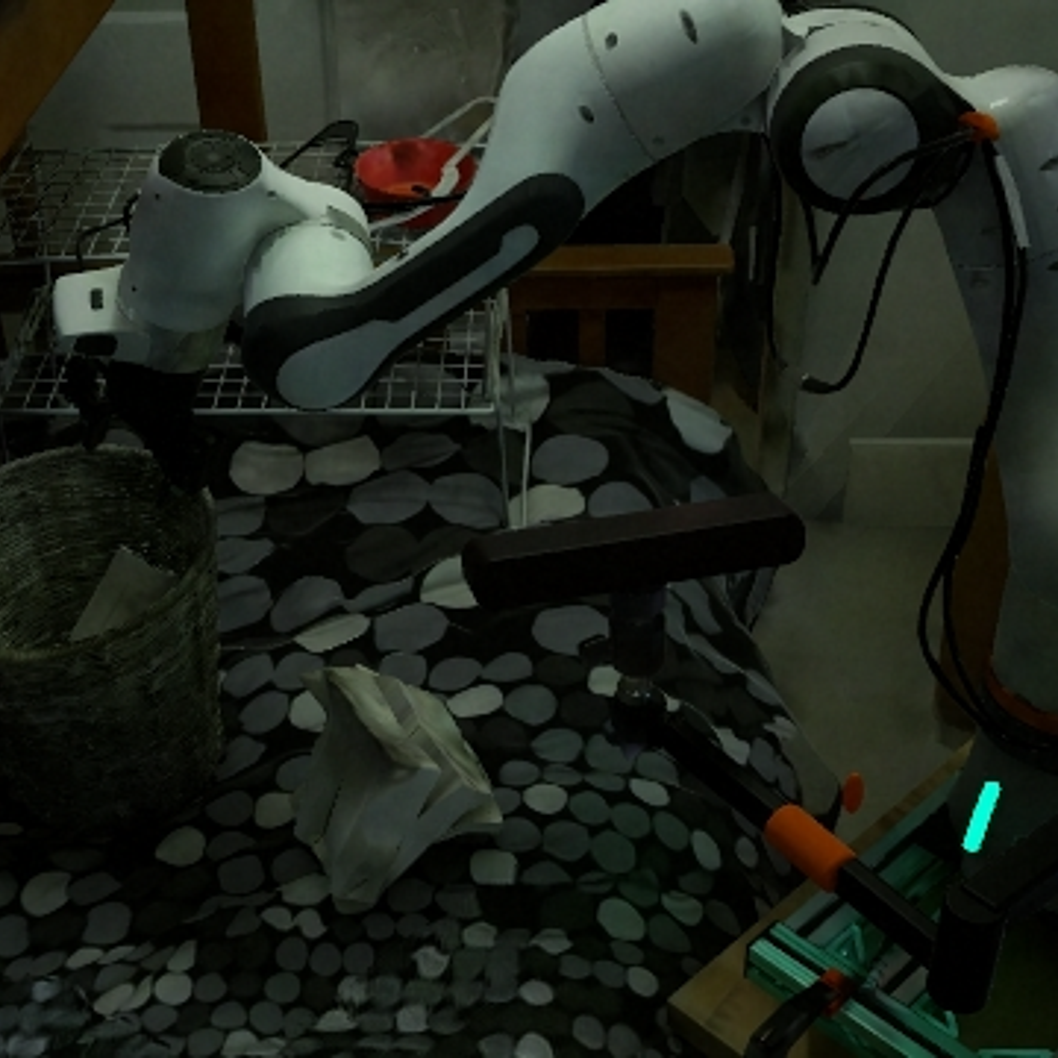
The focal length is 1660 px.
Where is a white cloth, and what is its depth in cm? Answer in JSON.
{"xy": [383, 762], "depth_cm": 131.2}
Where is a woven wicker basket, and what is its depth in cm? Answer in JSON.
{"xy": [1, 692], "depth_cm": 137.8}
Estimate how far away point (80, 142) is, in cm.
290.5
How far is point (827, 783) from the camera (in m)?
1.73
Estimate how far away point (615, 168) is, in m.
1.11
